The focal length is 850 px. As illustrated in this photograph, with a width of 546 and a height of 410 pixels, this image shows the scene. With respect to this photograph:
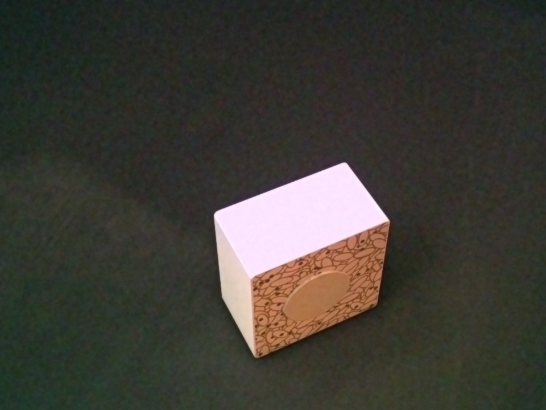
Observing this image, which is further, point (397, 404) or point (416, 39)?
point (416, 39)

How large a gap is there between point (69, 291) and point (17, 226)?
29 mm

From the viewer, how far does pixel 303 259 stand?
0.19 meters

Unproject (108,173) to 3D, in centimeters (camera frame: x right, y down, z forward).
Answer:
(-5.0, -1.0, 25.9)

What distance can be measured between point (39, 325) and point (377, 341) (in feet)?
0.29

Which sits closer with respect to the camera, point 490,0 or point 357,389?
point 357,389

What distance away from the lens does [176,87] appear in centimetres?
28.3

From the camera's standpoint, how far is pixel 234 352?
21.9cm

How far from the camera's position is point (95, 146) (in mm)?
266

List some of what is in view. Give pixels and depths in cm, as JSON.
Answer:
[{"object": "white block", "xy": [302, 226], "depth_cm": 19.7}]

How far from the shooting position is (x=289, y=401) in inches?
8.26

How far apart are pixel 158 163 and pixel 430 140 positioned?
0.280 feet

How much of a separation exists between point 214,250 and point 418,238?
0.191 feet

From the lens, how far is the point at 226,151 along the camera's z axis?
26.4cm

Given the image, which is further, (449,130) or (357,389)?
(449,130)

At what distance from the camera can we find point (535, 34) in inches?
11.76

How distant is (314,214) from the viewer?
19.9 centimetres

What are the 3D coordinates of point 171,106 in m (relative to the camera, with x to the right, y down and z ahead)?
(-0.033, -0.032, 0.277)
